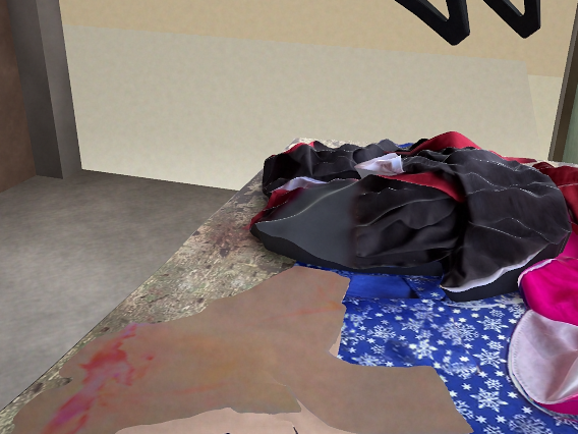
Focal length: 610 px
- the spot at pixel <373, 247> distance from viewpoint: 24 inches
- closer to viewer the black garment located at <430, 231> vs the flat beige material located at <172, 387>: The flat beige material
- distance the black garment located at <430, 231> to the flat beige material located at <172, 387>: 12 inches
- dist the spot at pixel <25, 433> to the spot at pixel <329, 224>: 14 inches
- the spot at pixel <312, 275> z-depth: 23 inches
